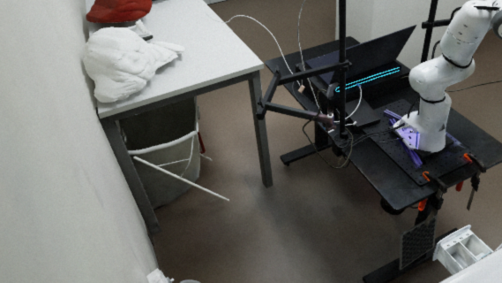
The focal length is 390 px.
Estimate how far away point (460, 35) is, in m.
1.198
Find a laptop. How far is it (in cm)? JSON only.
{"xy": [376, 55], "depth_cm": 176.9}
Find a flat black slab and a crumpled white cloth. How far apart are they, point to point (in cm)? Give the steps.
Flat black slab: pixel (370, 118), depth ≈ 172.3 cm
Crumpled white cloth: pixel (119, 60), depth ≈ 167.6 cm
Gap in the image plane ≈ 112.9 cm
Depth gap = 172.3 - 167.6 = 4.7 cm
Distance = √(gap in the image plane² + depth gap²) = √(112.9² + 4.7²) = 113.0 cm
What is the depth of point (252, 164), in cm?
266.1
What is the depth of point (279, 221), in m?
2.278
